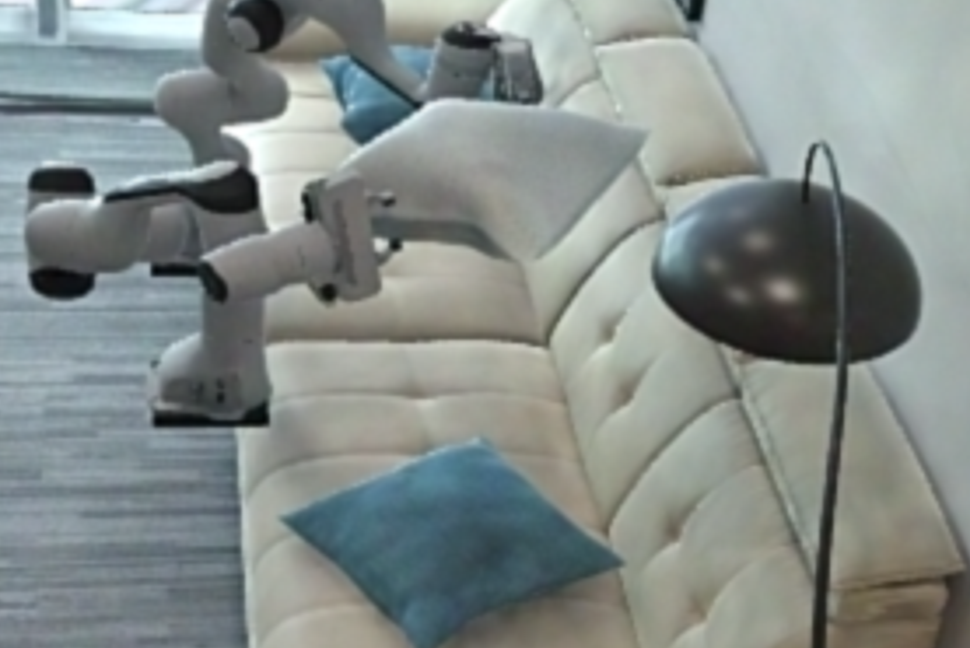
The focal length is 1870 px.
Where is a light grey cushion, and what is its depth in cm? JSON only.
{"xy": [541, 180], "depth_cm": 281.6}
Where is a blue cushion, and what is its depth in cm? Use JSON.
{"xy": [446, 523], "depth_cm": 307.3}
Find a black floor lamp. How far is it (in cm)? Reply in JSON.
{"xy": [845, 306], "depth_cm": 195.2}
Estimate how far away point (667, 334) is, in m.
3.417
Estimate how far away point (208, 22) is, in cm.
338.2
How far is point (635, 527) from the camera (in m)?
3.251
